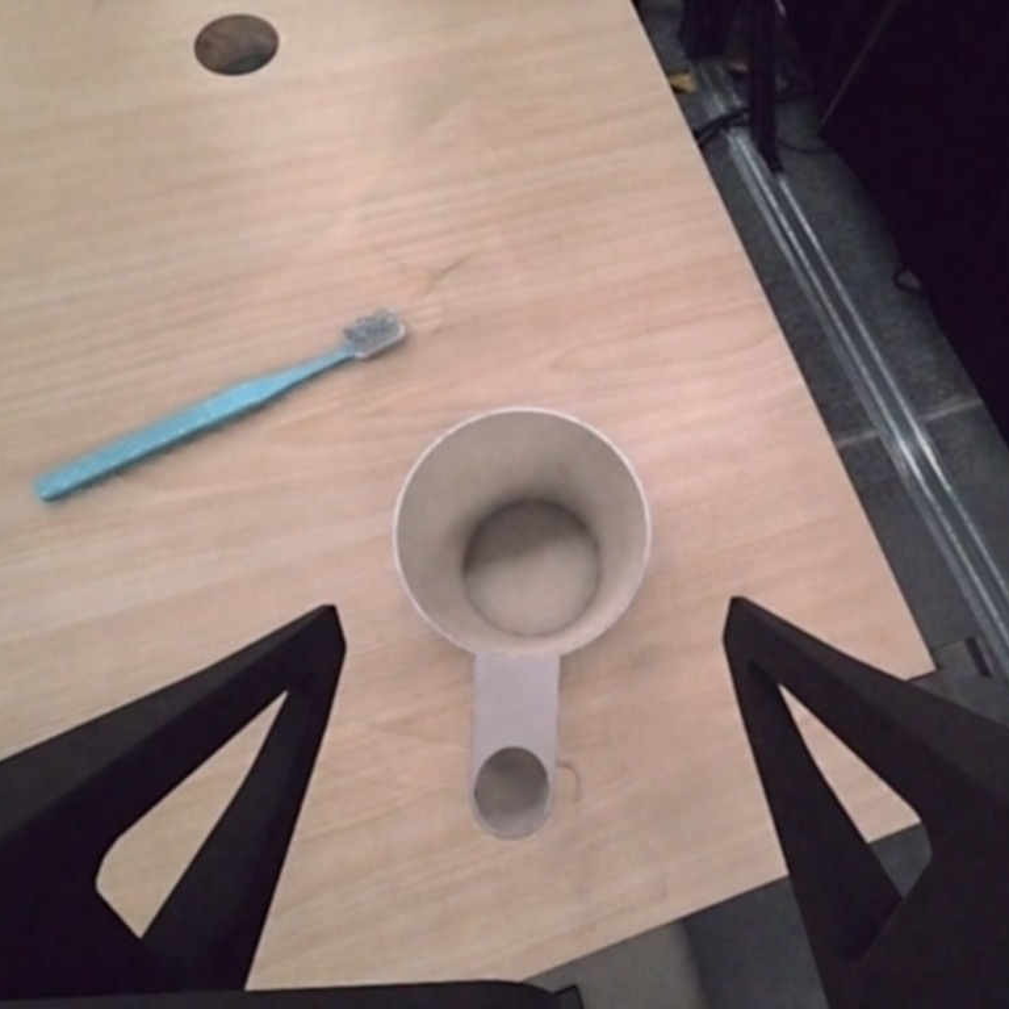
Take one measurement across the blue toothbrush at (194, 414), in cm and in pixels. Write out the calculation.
Real size ≈ 18.4 cm
Opposite edges: (34, 489), (398, 321)
Apparent size = sqrt((398 - 34)^2 + (489 - 321)^2) = 401 px
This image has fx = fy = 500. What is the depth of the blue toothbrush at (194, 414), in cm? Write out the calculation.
Distance from the camera = focal length * real size / apparent size = 500 * 18.4 / 401 = 22.9 cm
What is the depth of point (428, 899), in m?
0.20
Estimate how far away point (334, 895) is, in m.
0.20
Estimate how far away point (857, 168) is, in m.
1.05
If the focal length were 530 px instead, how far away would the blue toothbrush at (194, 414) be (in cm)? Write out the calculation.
Distance from the camera = focal length * real size / apparent size = 530 * 18.4 / 401 = 24.3 cm
